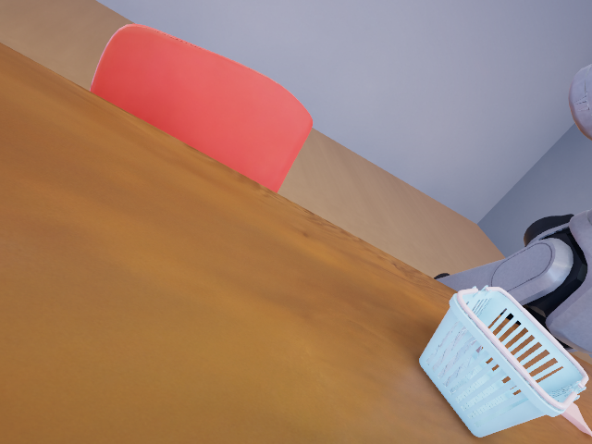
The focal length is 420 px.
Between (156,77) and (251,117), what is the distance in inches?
6.59

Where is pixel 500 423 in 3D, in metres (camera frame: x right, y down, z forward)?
(0.182, 0.179, 0.365)

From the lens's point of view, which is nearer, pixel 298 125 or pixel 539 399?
pixel 539 399

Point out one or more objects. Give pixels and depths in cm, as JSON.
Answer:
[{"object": "blue basket", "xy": [487, 391], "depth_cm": 45.9}, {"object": "pink slab", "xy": [576, 418], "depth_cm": 52.9}]

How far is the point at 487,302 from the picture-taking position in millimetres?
492

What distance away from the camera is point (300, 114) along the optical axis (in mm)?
768

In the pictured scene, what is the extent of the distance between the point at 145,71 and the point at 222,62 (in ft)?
0.400

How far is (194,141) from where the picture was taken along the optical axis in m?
0.739

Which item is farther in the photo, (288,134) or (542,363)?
(288,134)

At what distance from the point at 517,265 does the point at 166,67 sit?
2.623 ft

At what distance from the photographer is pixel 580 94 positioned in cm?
47.7

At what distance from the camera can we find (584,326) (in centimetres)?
77.6

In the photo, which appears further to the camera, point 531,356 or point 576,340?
point 576,340

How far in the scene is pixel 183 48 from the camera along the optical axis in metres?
0.659

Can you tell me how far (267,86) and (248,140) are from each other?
0.332 feet

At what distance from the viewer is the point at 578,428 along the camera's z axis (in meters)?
0.527

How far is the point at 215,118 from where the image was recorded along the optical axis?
2.413 feet

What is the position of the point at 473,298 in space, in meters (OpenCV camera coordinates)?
(0.191, 0.082, 0.445)
